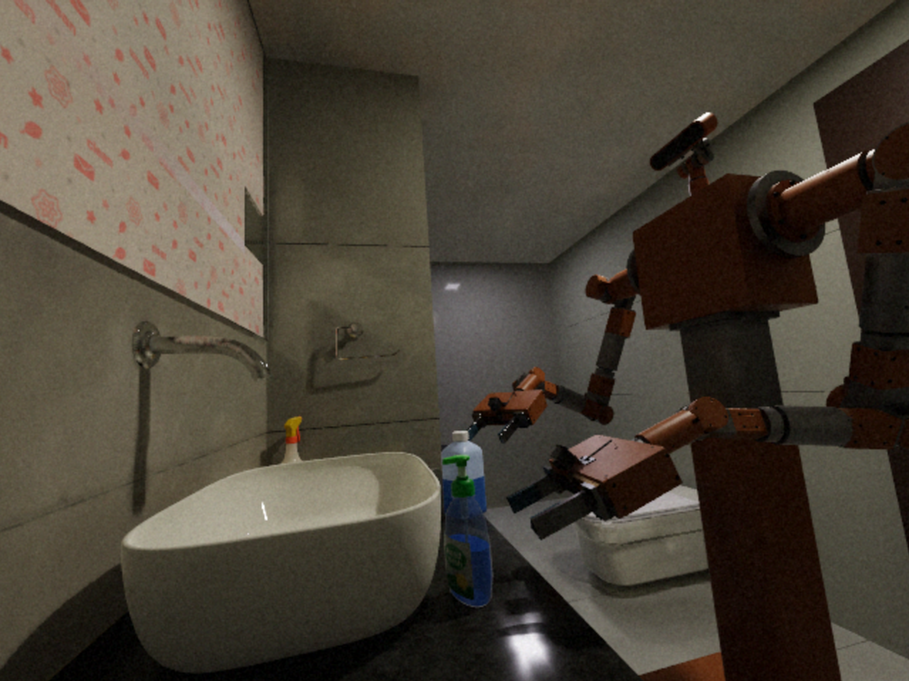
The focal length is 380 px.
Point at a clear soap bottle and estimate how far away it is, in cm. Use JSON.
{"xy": [471, 543], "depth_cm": 44.0}
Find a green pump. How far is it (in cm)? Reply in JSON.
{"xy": [458, 486], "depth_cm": 46.4}
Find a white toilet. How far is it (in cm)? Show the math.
Pixel: (660, 553)
Endpoints: (637, 518), (643, 582)
Size in pixels = √((643 − 637)² + (582 − 518)²) = 64 px
True size ≈ 28.7 cm
Distance from the camera = focal length × true size / size in pixels = 380 × 28.7 / 64 = 170.4 cm
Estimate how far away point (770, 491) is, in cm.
72.1
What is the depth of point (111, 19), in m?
0.482
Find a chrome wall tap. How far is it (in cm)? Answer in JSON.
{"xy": [151, 339], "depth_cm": 53.7}
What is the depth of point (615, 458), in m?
0.465
